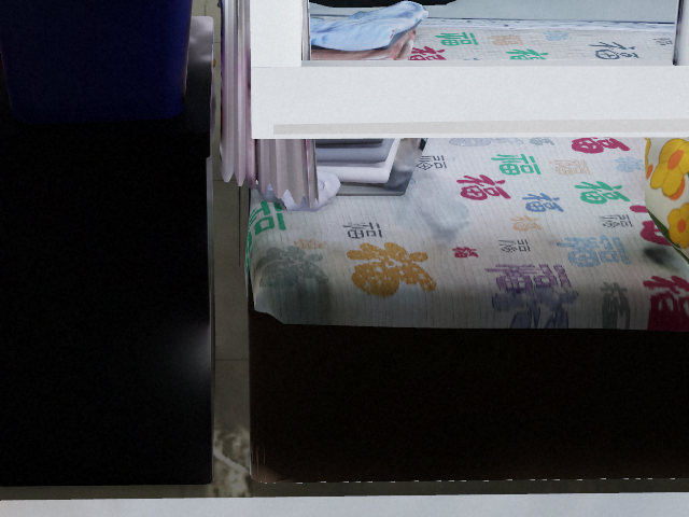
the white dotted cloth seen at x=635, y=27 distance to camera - 5.04 m.
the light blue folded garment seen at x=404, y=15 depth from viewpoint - 4.83 m.
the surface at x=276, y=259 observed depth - 4.08 m.
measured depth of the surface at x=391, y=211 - 4.25 m.
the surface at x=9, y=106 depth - 3.90 m.
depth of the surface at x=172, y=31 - 3.76 m.
